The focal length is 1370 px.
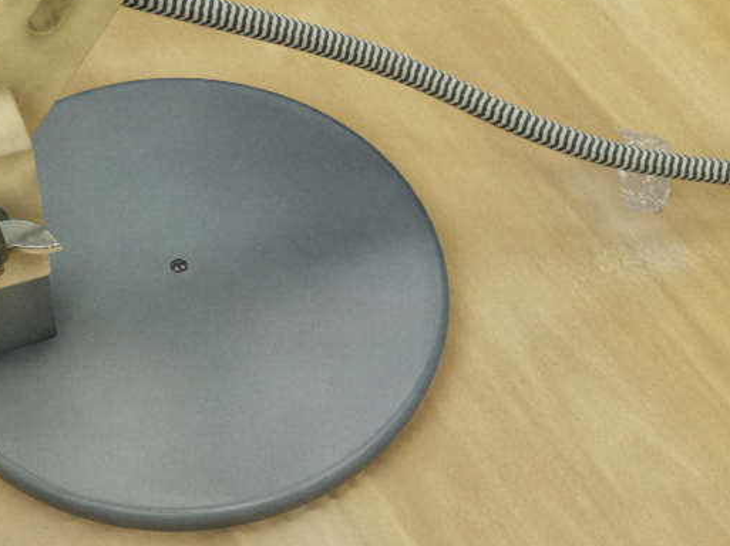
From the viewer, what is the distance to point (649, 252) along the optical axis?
407 mm

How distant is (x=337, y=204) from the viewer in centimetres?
39.3

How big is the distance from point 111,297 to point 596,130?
0.16 m

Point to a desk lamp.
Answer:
(251, 383)

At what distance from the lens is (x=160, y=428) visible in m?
0.34

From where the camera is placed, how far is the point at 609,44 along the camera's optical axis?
457 mm

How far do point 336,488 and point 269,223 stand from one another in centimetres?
8.1

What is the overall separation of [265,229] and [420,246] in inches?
1.72

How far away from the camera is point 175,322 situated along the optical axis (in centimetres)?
36.2

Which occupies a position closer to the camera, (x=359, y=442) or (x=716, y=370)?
(x=359, y=442)

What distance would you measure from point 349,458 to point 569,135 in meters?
0.11

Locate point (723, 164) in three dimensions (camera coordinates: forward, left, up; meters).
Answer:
(0.401, -0.101, 0.030)

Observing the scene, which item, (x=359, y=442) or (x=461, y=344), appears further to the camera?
(x=461, y=344)

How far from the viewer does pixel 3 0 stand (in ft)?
0.94

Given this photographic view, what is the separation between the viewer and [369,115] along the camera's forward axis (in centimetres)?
42.8

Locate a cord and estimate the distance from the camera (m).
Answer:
(649, 185), 0.395 m

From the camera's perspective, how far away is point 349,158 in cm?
40.5

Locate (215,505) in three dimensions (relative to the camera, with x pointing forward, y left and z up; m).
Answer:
(0.334, 0.037, -0.057)
